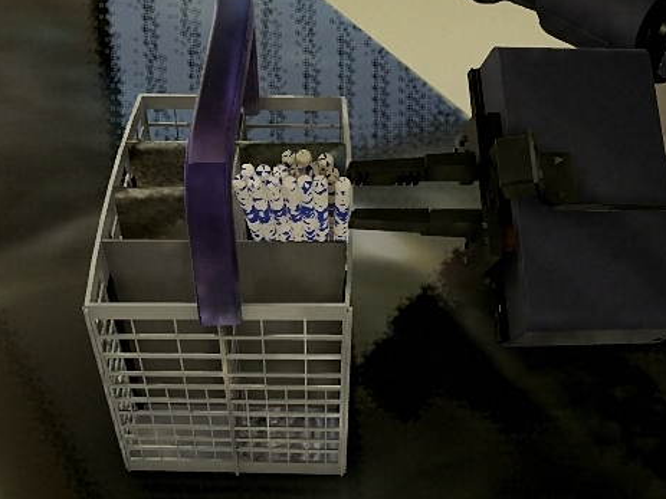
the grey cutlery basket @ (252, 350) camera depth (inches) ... 30
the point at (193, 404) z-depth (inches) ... 31
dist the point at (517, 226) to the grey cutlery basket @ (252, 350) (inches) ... 8
